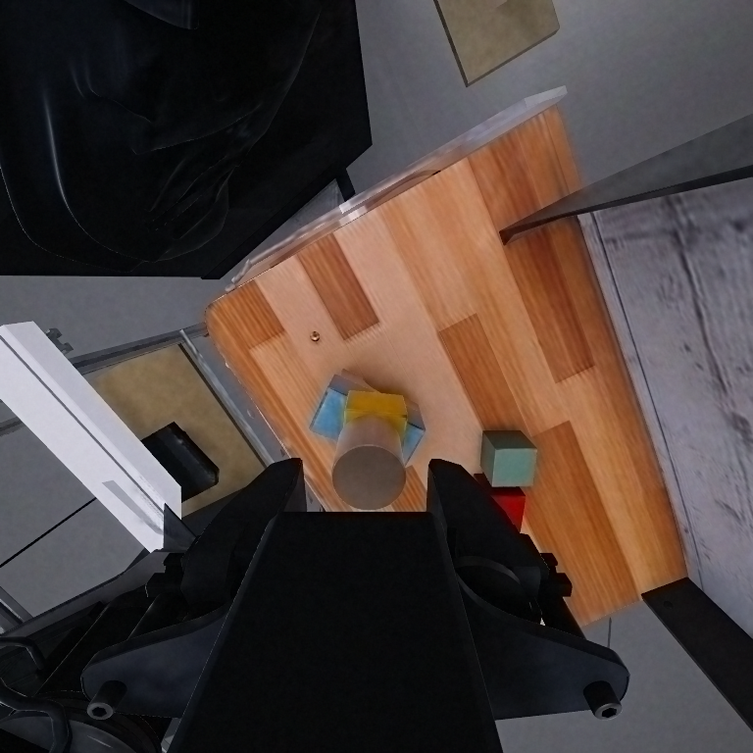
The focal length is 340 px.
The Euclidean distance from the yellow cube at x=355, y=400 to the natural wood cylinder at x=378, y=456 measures 45 millimeters.
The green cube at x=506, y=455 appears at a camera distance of 226 millimeters.
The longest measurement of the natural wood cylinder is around 40 millimeters.
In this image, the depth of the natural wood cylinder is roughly 127 millimeters.
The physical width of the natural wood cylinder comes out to 27 millimeters.
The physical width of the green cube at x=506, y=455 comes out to 40 millimeters.
